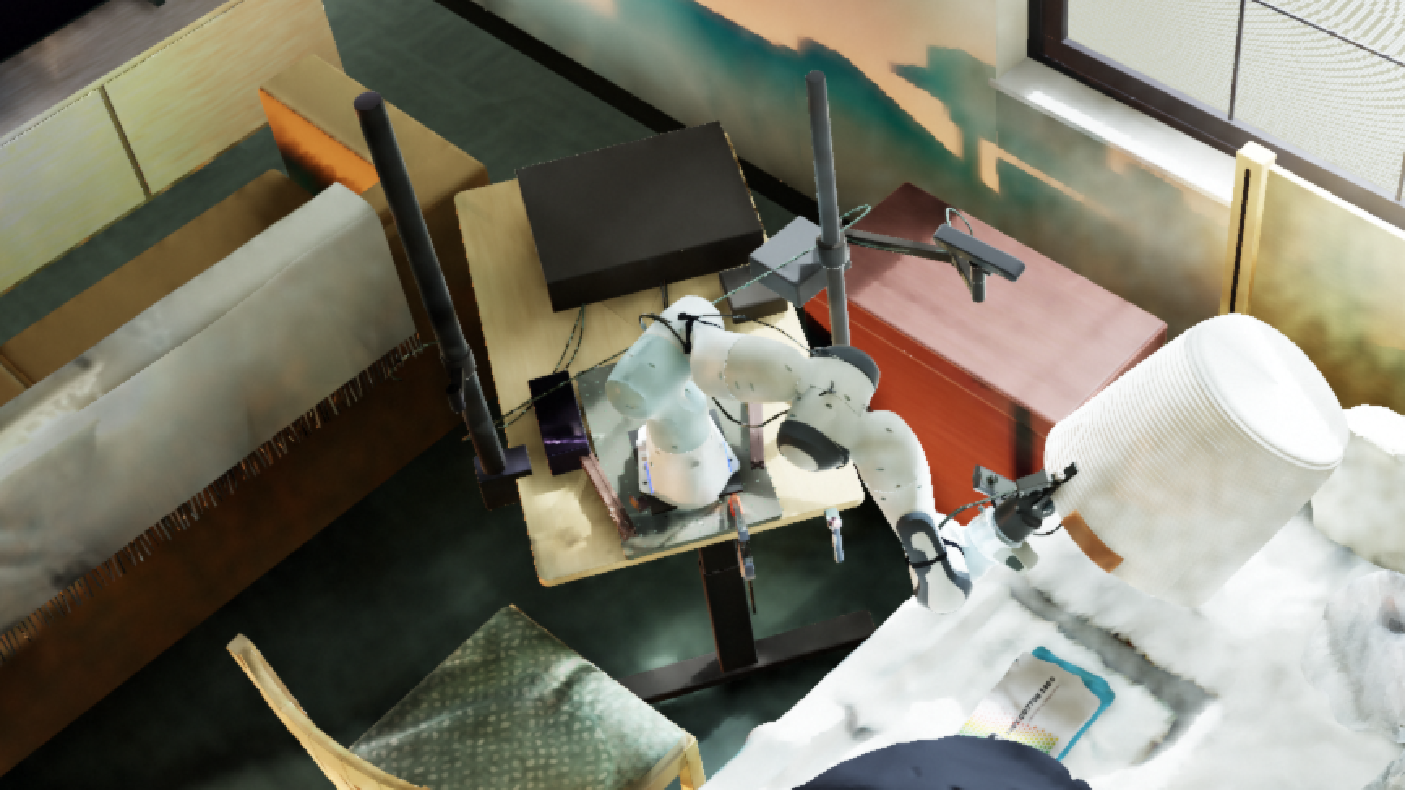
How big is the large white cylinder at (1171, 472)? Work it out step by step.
Actual size ~ 52.0 cm
Endpoints: (1088, 556), (1297, 347)
Apparent size = sqrt((1297 - 1088)**2 + (556 - 347)**2) = 296 px
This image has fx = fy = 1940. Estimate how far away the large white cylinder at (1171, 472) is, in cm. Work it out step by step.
Depth = focal length * actual size / apparent size = 1940 * 52.0 / 296 = 340.8 cm
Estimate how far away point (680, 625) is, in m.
4.295
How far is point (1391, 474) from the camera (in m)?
3.409
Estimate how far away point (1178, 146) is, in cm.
402.8
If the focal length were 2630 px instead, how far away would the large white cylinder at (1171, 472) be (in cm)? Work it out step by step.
Depth = focal length * actual size / apparent size = 2630 * 52.0 / 296 = 462.0 cm
